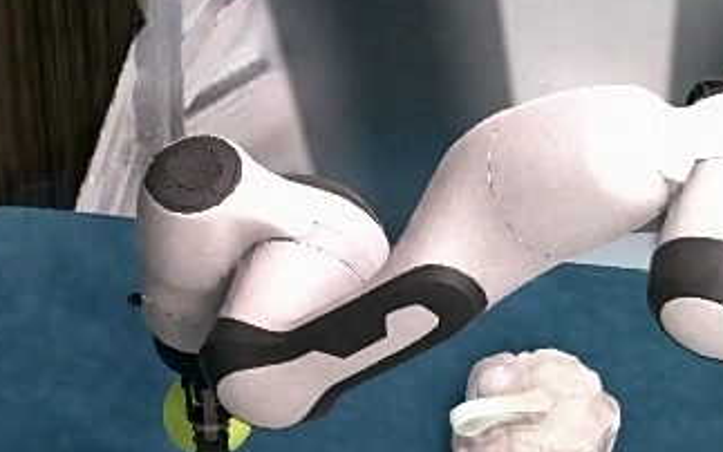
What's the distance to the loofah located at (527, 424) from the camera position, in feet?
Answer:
14.9 ft, roughly.
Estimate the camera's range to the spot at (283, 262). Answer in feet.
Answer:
The spot at (283, 262) sits about 13.8 ft away.
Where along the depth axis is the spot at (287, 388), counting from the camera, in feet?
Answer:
13.7 ft.
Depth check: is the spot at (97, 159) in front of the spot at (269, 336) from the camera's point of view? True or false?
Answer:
false
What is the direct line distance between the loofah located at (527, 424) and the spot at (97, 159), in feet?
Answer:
The distance is about 3.1 ft.
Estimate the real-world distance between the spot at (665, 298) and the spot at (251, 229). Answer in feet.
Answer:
Approximately 1.3 ft.
